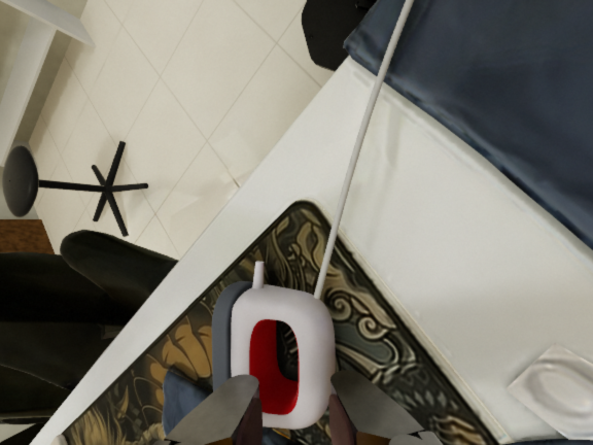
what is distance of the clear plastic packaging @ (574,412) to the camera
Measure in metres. The camera is 0.152 m from the clear plastic packaging @ (574,412).
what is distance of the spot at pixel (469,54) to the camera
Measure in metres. The camera is 0.169 m from the spot at pixel (469,54).
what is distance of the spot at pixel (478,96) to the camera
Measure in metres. The camera is 0.166 m from the spot at pixel (478,96).
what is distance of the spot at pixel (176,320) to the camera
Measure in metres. The camera is 0.304 m from the spot at pixel (176,320).
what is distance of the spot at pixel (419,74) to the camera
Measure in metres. The camera is 0.181 m from the spot at pixel (419,74).
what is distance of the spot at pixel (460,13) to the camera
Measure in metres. The camera is 0.172 m from the spot at pixel (460,13).
